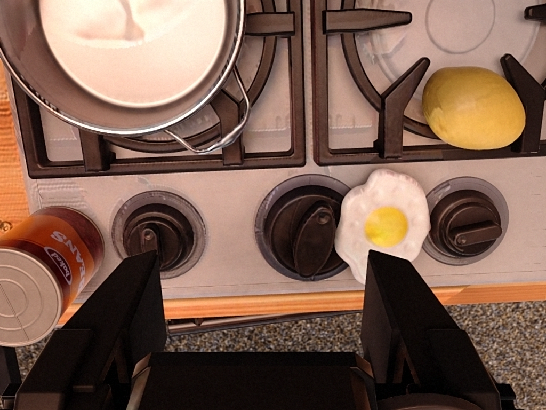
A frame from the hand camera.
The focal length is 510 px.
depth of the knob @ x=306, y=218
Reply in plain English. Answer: Around 9.6 inches.
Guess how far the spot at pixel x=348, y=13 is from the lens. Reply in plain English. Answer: 8.7 inches, roughly.
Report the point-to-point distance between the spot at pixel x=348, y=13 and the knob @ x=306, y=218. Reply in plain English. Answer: I get 3.7 inches.
